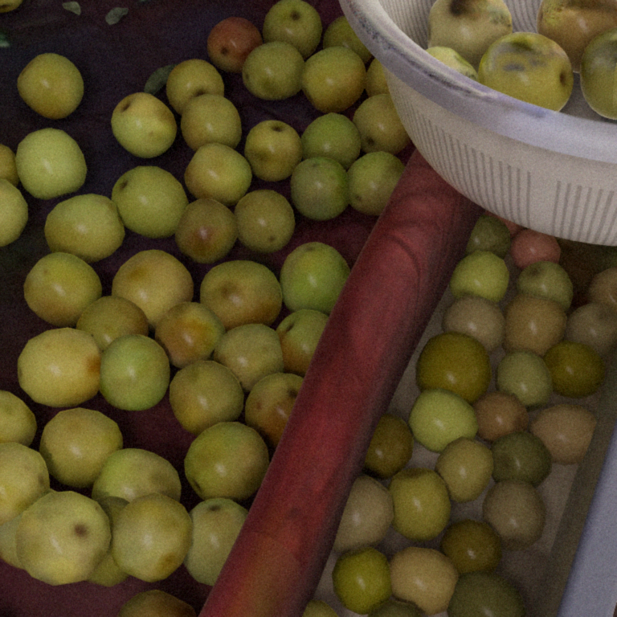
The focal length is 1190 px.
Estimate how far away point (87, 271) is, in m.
0.558
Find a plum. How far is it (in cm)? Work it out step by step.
Pixel: (153, 555)
Edges: (132, 575), (171, 498)
Apparent span = √((171 − 132)² + (575 − 498)²) = 86 px
Real span ≈ 3.3 cm
Depth = focal length × real span ÷ apparent span = 1190 × 3.3 ÷ 86 = 45.7 cm
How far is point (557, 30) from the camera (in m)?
0.556
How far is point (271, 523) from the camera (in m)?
0.419
